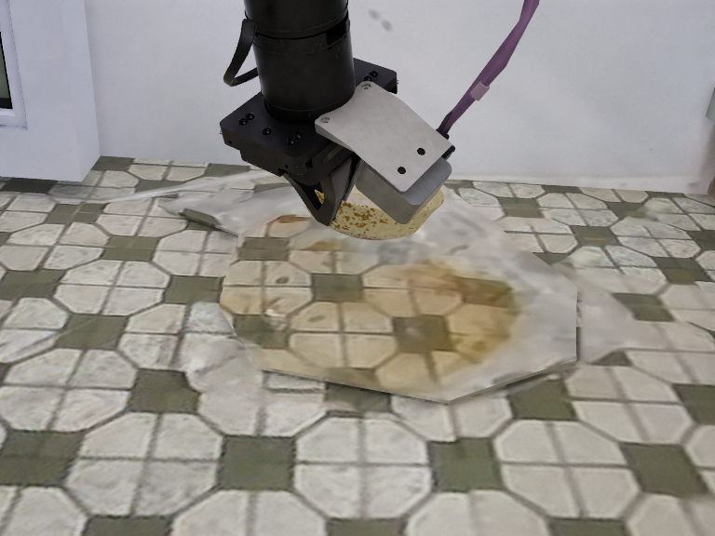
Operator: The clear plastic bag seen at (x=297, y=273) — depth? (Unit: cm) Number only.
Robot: 60.2
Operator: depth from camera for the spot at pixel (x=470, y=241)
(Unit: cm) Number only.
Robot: 68.0
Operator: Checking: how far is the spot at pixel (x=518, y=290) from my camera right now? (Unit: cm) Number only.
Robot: 61.0
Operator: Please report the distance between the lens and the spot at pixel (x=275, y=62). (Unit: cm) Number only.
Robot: 40.9
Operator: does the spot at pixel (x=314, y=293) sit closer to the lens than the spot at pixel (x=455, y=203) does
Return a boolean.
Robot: True
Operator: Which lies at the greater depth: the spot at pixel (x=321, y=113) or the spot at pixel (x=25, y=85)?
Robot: spot at pixel (x=25, y=85)
